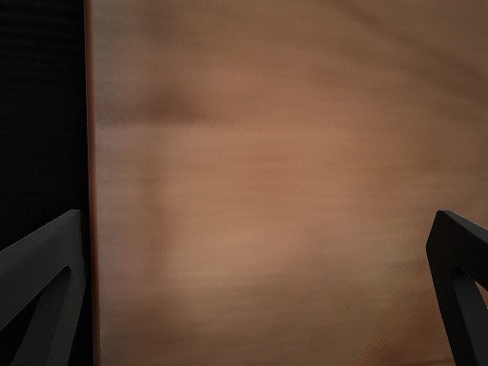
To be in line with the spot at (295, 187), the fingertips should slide 10 millimeters right.
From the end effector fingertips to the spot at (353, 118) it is 40 millimeters.
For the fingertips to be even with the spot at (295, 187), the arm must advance 11 millimeters.
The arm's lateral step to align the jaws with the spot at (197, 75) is 16 millimeters left.
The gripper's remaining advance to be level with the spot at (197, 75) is 16 millimeters.
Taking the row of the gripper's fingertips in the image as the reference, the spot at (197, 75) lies above it.
